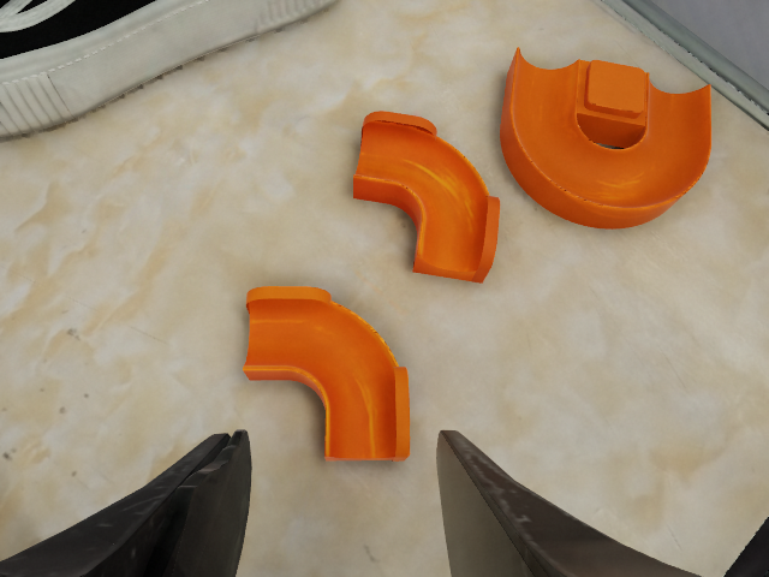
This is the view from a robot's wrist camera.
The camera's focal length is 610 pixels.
[request] Looking at this frame, should the TCP go left to align with the orange curved toy located at x=579, y=113?
[reply] No
[request] Measure the gap from the fingertips to the spot at pixel x=305, y=207. Round it.
[reply] It measures 16 centimeters.
[request] Along the approach axis only, how far from the fingertips to the orange curved toy located at x=579, y=113? Round it.
[reply] 18 centimeters ahead.
[request] how far is the hand from the orange marble run bend located at x=340, y=346 at the finger tips
Round it.
[reply] About 11 centimeters straight-line.
